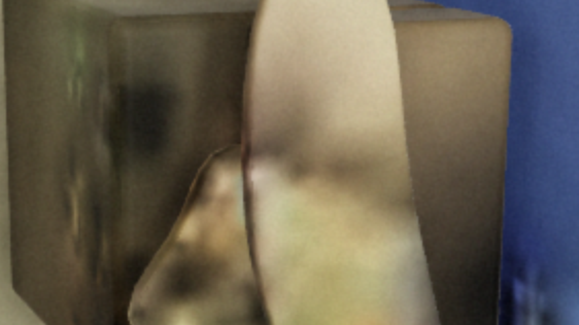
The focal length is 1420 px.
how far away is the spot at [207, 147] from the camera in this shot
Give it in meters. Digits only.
0.295

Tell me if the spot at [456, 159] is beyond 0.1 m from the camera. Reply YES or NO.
YES

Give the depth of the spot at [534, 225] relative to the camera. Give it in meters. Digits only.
0.301

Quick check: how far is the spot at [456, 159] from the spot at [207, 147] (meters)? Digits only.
0.052

